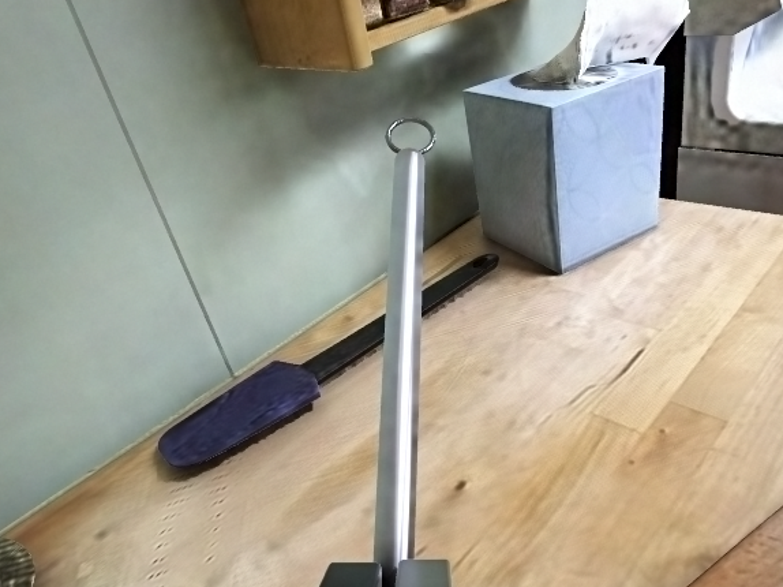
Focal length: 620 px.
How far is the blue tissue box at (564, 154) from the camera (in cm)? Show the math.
Real size ~ 14.3 cm
Endpoints: (563, 82), (567, 271)
Size in pixels = sqrt((567 - 563)**2 + (271 - 82)**2) = 189 px
Distance = focal length * real size / size in pixels = 620 * 14.3 / 189 = 46.9 cm
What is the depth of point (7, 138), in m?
0.33
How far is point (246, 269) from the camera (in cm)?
45.5
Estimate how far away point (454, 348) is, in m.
0.44
